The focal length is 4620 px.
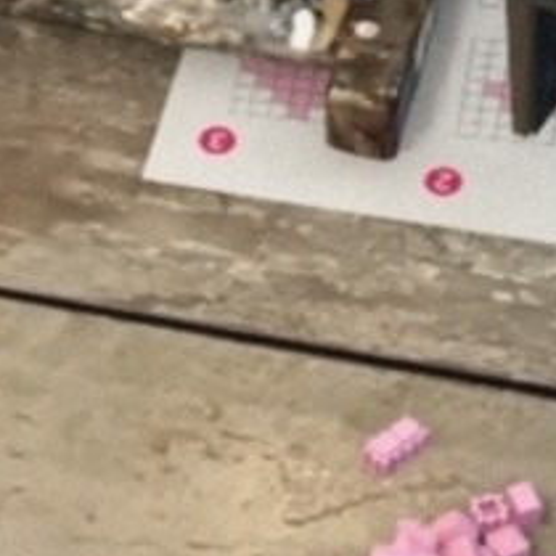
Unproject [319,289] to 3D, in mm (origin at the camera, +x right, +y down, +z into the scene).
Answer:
(10, 3, 1139)

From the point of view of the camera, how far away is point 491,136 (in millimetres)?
1169

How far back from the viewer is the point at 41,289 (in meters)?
1.14

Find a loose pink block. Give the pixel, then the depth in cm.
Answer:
(409,435), 109.9 cm

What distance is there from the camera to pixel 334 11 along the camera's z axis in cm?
117.5

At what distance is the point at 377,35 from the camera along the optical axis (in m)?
1.17

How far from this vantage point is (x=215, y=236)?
1.15 meters

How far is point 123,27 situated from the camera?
1182mm

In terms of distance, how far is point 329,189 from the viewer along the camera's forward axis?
1158mm

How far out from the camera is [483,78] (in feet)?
3.88

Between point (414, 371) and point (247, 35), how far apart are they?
0.11 m

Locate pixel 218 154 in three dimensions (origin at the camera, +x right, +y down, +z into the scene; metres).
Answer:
(-0.015, -0.031, 1.166)
